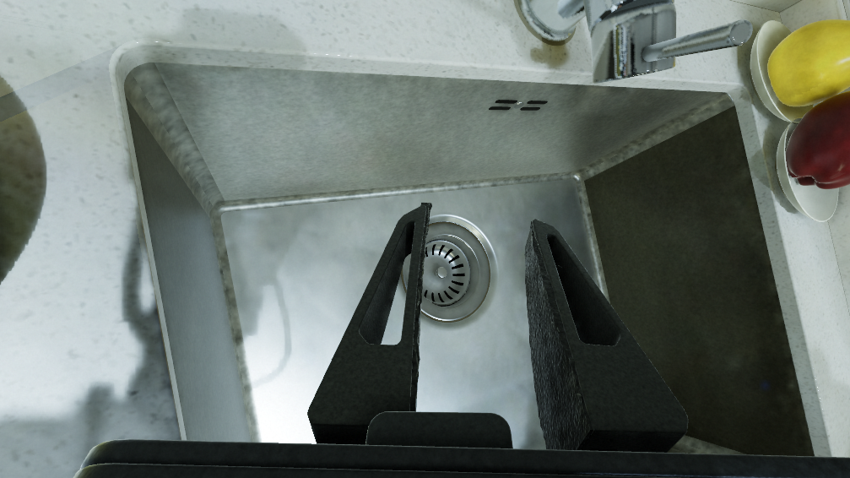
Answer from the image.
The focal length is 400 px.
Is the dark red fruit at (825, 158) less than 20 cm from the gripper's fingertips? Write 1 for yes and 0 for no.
0
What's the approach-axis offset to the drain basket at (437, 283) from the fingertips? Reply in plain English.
Something like 24.9 cm.
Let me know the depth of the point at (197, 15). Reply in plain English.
18.0 cm from the camera.
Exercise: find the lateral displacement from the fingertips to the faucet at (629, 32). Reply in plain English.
Probably 9.1 cm to the right.
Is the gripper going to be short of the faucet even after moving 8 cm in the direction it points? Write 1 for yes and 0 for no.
1
